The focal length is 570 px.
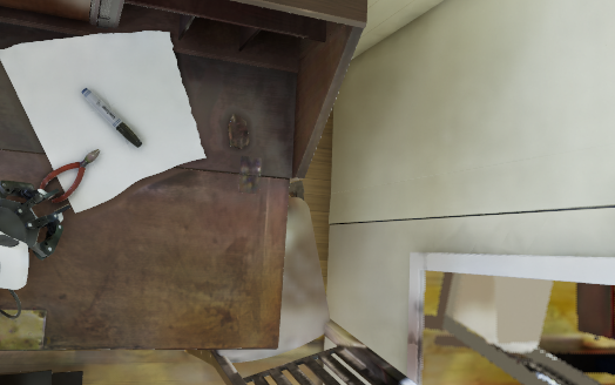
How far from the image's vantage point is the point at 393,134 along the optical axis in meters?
1.693

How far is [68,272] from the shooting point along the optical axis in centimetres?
97.9

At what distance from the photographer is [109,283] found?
100.5cm

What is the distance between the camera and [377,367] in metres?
1.272

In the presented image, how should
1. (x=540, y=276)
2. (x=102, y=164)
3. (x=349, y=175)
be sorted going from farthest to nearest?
(x=349, y=175)
(x=540, y=276)
(x=102, y=164)

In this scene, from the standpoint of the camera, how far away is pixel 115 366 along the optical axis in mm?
1743

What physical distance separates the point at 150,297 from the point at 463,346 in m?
0.707

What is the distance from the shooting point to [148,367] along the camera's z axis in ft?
5.840

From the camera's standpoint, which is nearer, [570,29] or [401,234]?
[570,29]

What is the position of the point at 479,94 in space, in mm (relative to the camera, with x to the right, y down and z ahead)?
(399, -228, 1349)

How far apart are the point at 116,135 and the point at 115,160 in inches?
1.76

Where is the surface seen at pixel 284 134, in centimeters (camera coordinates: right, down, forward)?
(-4.7, -11.7, 114.9)

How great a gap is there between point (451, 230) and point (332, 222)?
67.4cm

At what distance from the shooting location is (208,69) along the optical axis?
1.097 meters

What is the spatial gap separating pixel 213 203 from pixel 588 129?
2.304ft

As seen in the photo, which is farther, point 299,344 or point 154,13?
point 299,344

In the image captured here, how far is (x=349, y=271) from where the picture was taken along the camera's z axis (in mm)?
1878
